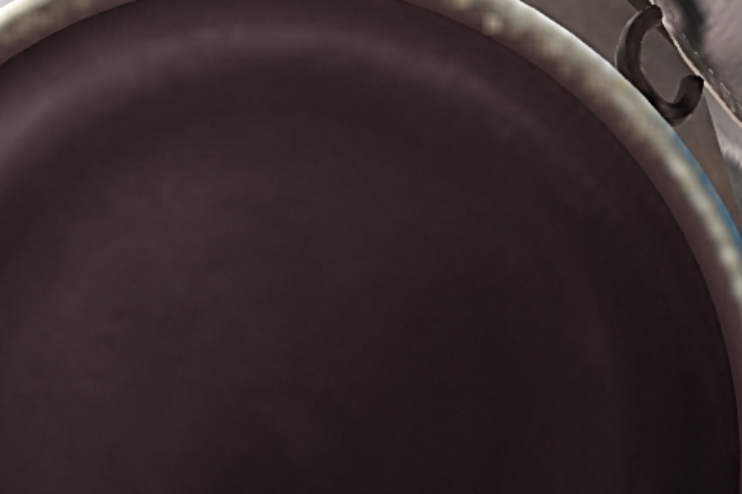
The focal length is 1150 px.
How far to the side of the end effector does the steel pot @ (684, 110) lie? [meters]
I'd say 0.134 metres right.
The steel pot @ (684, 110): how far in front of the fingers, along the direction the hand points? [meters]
0.241 metres in the pointing direction.
